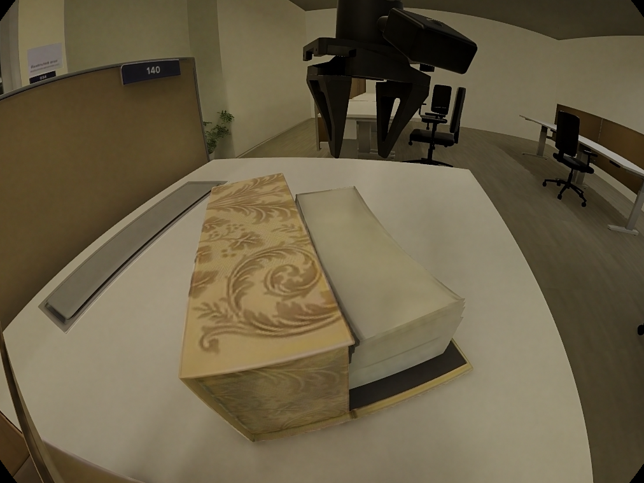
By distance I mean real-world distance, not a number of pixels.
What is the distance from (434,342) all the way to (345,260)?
0.103 metres

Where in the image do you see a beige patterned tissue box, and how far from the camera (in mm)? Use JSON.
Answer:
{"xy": [289, 369], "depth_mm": 124}

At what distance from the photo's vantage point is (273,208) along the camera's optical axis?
0.739 ft

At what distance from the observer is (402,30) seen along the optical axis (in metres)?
0.109

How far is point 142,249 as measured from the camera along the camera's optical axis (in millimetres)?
395

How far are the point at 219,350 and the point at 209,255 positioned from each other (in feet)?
0.267

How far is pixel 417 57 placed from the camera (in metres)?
0.110

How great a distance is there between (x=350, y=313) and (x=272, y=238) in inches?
2.95

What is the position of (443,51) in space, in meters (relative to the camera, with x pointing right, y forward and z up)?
(0.064, 0.107, 0.100)

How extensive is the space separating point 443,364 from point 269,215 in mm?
204

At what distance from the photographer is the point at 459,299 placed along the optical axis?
170mm

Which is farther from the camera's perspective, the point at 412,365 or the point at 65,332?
the point at 65,332

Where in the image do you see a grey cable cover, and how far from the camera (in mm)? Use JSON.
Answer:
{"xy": [125, 249], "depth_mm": 396}

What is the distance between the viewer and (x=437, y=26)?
0.101 metres

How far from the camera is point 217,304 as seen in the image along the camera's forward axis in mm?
137

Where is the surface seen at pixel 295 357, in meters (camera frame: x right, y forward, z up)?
(-0.011, 0.108, -0.050)

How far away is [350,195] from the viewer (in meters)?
0.320

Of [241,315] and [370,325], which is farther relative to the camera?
[370,325]

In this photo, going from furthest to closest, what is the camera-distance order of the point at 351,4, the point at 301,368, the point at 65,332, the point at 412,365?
1. the point at 65,332
2. the point at 412,365
3. the point at 351,4
4. the point at 301,368
